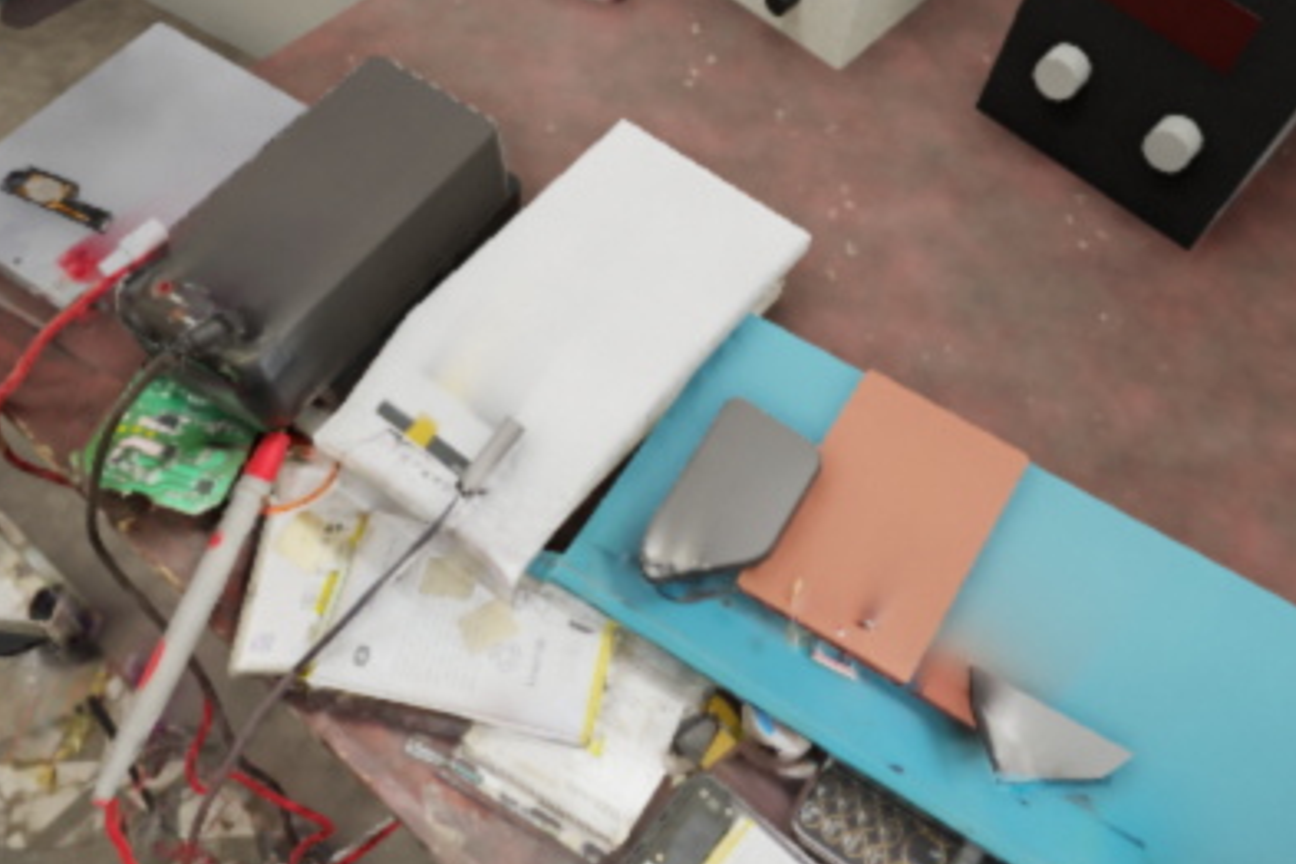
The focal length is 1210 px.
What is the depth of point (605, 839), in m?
0.392
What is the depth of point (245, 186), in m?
0.435
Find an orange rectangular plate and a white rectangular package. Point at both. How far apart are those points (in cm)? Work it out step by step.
Orange rectangular plate: pixel (941, 479), depth ≈ 42.7 cm
White rectangular package: pixel (558, 324), depth ≈ 43.8 cm
Difference across the image ≈ 14.7 cm
Depth difference = 43.8 - 42.7 = 1.1 cm
Distance = √(difference across the image² + depth difference²) = √(14.7² + 1.1²) = 14.7 cm
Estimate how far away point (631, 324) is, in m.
0.439
